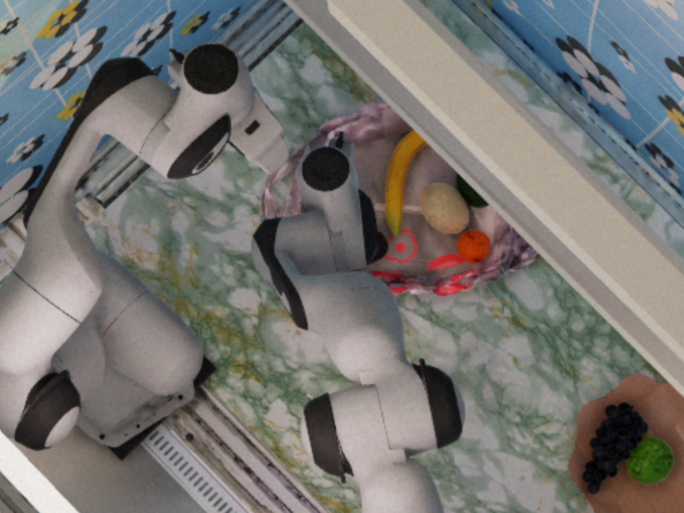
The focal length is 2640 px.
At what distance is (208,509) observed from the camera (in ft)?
13.23

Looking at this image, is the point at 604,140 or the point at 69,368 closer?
the point at 69,368

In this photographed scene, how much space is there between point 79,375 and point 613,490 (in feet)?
2.93

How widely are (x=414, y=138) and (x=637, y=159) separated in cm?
35.4

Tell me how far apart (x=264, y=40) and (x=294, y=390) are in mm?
567

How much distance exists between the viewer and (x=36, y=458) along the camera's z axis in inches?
159.78

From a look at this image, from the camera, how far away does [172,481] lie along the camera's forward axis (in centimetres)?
404.4

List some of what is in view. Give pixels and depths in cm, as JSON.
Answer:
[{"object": "bright green fruit", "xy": [644, 469], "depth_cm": 395.3}, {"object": "beige fruit", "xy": [433, 204], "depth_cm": 405.3}, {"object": "dark grapes", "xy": [629, 422], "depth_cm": 395.6}, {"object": "yellow banana", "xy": [401, 156], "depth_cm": 409.7}]

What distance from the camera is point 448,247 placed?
13.436 feet

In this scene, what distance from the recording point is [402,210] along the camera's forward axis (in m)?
4.10

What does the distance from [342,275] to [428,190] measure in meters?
0.48

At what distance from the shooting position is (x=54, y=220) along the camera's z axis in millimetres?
3340

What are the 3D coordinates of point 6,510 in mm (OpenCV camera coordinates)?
(-391, 296, 3081)

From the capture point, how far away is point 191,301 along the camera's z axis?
409.8cm

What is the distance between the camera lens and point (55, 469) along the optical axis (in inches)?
159.61

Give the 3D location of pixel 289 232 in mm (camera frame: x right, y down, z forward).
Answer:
(-75, -34, 3782)
